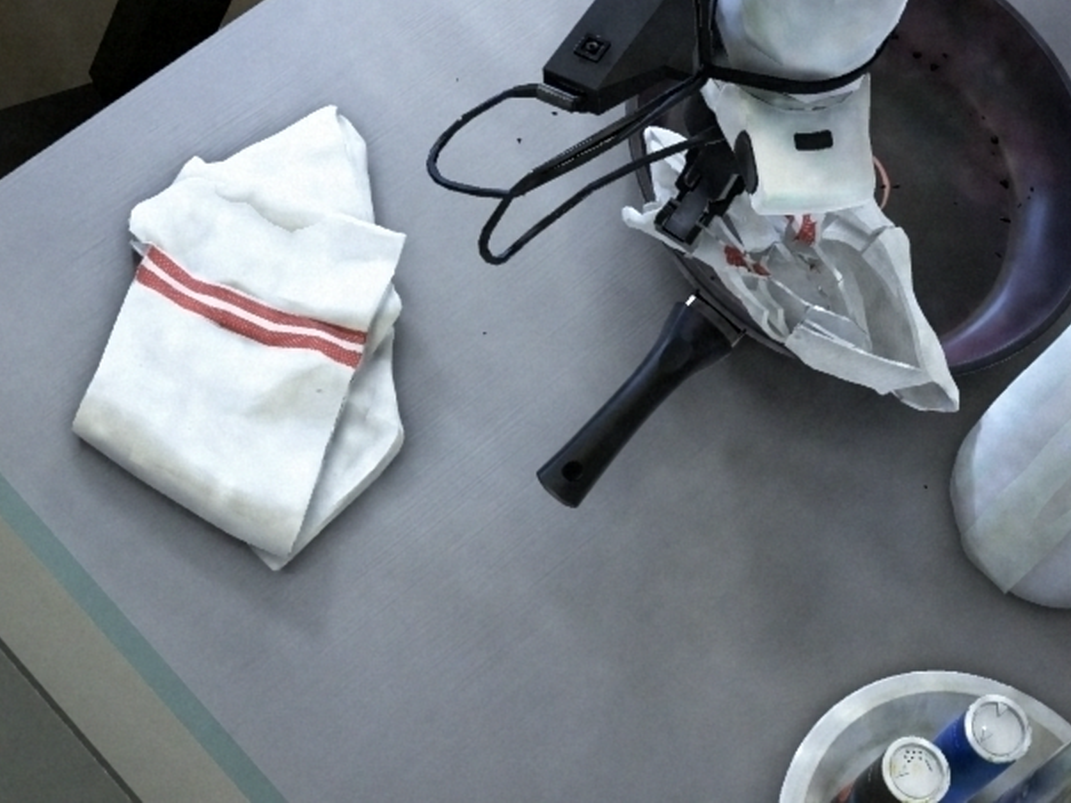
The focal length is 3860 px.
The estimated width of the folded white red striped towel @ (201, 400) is 0.19 m.
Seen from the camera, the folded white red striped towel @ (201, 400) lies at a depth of 2.20 m.
